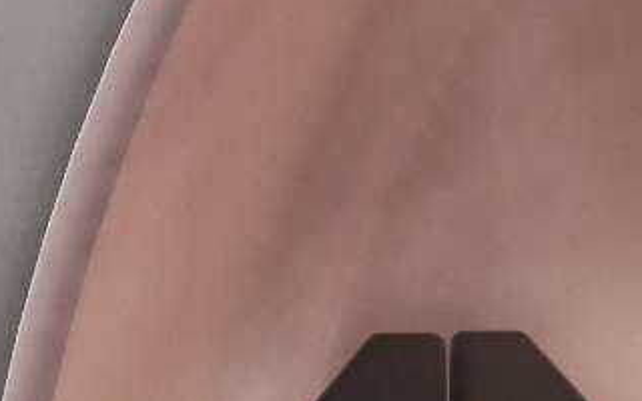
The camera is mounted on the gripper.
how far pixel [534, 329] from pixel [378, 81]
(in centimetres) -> About 2.0 cm
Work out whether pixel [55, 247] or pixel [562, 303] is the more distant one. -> Pixel [562, 303]
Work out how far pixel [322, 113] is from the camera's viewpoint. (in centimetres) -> About 10.6 cm
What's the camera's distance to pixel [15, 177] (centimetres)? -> About 11.3 cm
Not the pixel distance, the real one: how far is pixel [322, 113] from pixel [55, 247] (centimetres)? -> About 2.4 cm
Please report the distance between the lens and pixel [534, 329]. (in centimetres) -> About 11.4 cm
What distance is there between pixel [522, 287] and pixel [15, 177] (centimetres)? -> About 3.4 cm
